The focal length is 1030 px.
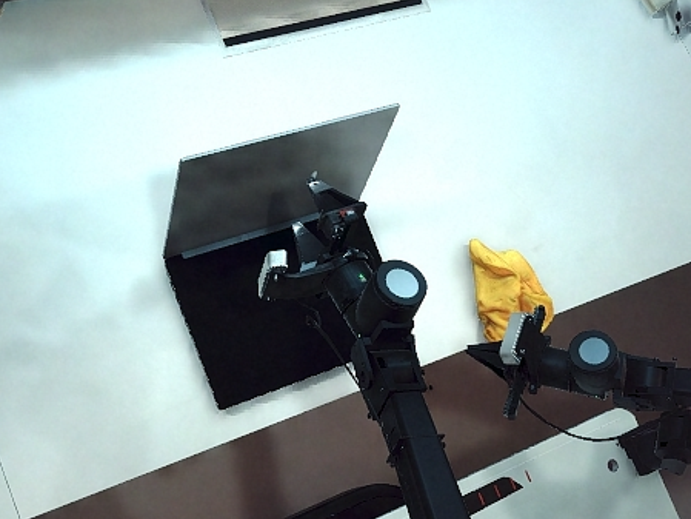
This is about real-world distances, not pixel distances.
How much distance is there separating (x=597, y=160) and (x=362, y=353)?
812mm

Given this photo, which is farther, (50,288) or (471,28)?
(471,28)

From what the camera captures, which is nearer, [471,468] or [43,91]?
[43,91]

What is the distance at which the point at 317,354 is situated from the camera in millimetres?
1473

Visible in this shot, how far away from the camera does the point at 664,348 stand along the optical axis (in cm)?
266.6

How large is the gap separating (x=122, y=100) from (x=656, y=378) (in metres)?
0.845

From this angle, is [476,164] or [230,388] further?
[476,164]

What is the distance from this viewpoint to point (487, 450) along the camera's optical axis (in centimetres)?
239.3

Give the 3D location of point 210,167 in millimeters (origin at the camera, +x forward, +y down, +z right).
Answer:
(1290, -116, -171)

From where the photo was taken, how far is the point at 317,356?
1.472 meters

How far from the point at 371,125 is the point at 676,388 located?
53.6 cm

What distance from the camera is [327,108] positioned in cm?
161.7

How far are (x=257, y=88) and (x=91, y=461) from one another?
0.615 m

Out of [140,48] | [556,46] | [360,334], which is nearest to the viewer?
[360,334]

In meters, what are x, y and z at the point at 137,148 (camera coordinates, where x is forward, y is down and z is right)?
(1.479, -0.160, -0.301)

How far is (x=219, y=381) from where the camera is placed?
1.407m

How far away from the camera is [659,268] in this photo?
1770 millimetres

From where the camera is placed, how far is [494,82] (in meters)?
1.754

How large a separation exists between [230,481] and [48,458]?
0.875 m

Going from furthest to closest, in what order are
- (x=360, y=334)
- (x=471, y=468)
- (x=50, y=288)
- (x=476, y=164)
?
(x=471, y=468), (x=476, y=164), (x=50, y=288), (x=360, y=334)

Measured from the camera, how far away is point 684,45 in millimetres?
1945

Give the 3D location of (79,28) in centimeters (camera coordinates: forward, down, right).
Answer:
(149.9, -33.8, -39.0)

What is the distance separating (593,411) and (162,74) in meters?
1.485
